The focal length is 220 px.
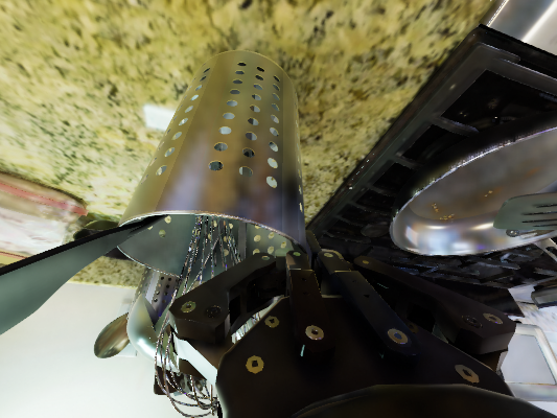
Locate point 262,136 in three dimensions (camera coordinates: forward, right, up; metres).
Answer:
(0.135, -0.012, 0.046)

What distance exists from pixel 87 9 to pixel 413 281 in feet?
1.08

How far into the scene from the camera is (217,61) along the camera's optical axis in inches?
7.20

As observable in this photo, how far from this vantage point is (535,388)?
586 mm

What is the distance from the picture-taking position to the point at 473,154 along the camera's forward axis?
0.24 m

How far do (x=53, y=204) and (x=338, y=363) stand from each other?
51.7cm

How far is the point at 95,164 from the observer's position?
320mm

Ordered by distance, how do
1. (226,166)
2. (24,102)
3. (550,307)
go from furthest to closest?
(550,307) > (24,102) > (226,166)

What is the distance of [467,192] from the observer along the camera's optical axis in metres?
0.36

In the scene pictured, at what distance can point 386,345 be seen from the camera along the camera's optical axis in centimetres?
6.6

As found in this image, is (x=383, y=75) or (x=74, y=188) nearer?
(x=383, y=75)

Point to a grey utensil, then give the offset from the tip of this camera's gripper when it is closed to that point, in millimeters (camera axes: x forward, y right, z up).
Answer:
(520, 205), offset (165, 316, 31)

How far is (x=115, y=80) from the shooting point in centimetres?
22.7

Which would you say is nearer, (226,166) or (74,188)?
(226,166)

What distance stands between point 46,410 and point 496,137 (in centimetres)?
80.7

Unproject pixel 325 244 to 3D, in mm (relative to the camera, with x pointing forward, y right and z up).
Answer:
(569, 113, -90)

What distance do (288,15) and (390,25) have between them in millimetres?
94

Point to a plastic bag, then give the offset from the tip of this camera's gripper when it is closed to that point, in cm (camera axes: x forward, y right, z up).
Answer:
(2,205), offset (14.4, -48.0, 3.2)

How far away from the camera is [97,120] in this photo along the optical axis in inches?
10.33

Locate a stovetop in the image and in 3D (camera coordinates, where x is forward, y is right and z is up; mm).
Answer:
(487, 55), at (221, 190, 142)
